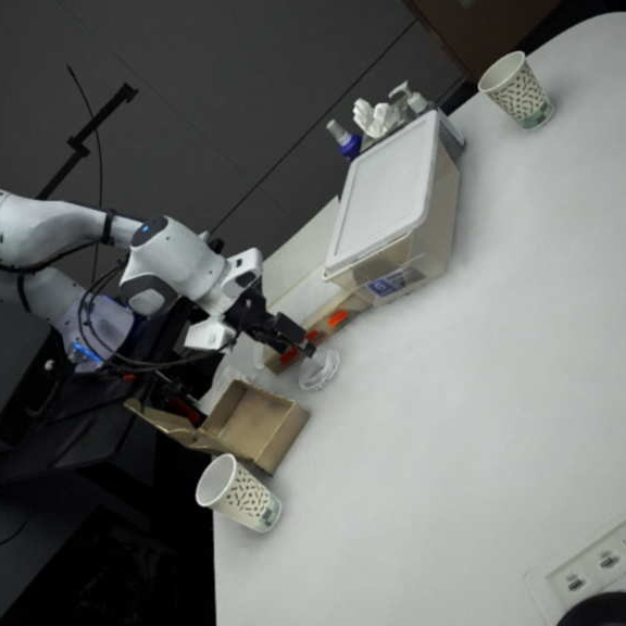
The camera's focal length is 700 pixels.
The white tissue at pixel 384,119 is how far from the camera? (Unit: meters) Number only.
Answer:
1.35
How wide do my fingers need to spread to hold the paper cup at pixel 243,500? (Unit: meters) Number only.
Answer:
0.07
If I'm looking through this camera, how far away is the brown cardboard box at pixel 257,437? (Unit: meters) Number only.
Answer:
1.26
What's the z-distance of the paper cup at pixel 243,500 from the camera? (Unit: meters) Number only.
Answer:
1.03
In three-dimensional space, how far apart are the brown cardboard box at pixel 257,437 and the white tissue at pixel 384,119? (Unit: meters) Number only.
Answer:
0.65
